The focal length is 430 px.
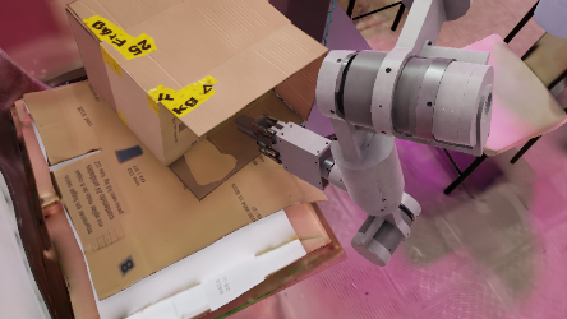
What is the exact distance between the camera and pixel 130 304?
75.4 cm

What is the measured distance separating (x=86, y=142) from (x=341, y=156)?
0.597m

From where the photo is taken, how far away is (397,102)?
0.347 metres

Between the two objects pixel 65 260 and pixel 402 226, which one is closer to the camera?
pixel 402 226

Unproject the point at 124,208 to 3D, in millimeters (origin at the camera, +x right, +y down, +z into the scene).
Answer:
(-299, 93, 805)

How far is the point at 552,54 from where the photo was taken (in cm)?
153.7

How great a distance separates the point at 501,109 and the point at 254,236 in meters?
1.135

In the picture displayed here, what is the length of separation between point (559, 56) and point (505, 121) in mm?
317

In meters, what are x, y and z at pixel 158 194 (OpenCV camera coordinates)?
(-0.241, 0.068, 0.828)

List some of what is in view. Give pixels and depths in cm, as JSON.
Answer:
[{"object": "white flattened carton", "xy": [183, 289], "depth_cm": 77.7}]

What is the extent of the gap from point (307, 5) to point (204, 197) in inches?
25.22

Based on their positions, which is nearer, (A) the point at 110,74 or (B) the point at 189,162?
(A) the point at 110,74

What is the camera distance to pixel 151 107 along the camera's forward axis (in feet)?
2.317

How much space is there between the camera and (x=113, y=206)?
2.635 feet

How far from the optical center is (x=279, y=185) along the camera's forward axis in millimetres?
874

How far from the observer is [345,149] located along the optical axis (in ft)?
1.504

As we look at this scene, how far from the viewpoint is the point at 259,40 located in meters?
0.769

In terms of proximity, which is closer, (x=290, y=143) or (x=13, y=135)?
(x=290, y=143)
